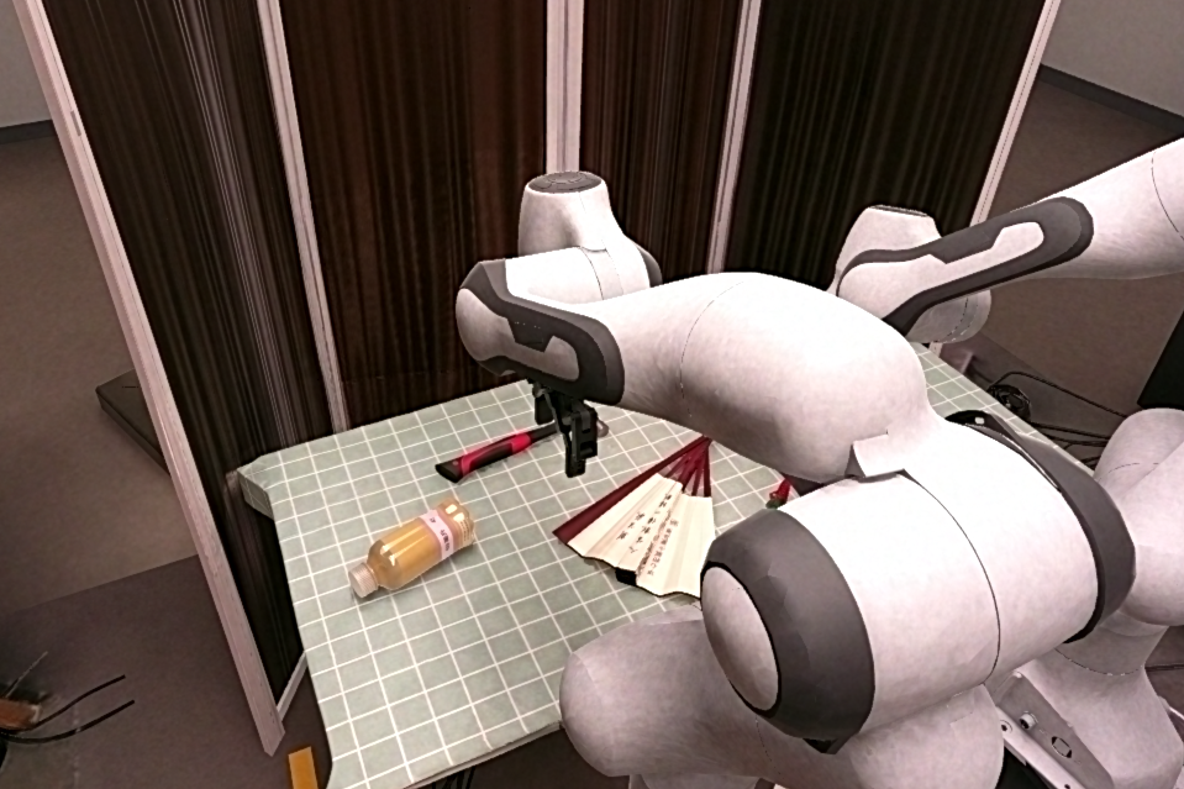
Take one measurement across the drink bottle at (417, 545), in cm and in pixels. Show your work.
Real span ~ 15.0 cm
Edges: (374, 572), (468, 515)
Span in pixels = sqrt((468 - 374)**2 + (572 - 515)**2) = 110 px
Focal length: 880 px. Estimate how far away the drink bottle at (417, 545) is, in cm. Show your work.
Depth = focal length * real span / span in pixels = 880 * 15.0 / 110 = 120.0 cm
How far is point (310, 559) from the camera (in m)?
1.250
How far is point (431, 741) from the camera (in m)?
1.030
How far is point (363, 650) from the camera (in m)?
1.131
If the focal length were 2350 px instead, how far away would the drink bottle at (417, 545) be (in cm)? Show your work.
Depth = focal length * real span / span in pixels = 2350 * 15.0 / 110 = 320.5 cm
